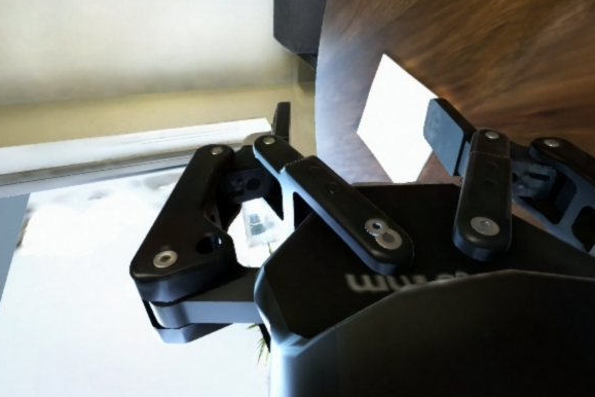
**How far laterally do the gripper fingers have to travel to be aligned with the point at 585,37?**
That's 15.2cm right.

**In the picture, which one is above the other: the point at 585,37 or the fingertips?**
In the picture, the point at 585,37 is above the fingertips.

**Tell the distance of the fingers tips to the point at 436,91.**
I estimate 19.0cm.

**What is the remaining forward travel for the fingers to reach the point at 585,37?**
It's 5.4cm.

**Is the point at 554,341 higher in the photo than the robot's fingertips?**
No.

